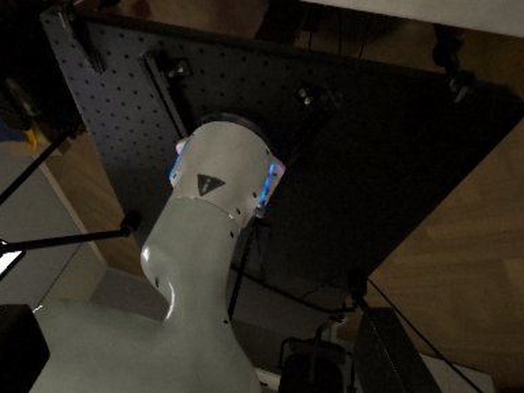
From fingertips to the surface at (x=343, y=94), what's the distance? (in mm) approximately 380 mm
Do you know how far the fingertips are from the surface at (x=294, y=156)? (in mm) approximately 394 mm
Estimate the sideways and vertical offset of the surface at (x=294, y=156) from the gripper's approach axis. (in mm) right 99 mm and down 89 mm
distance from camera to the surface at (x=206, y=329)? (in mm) approximately 281 mm
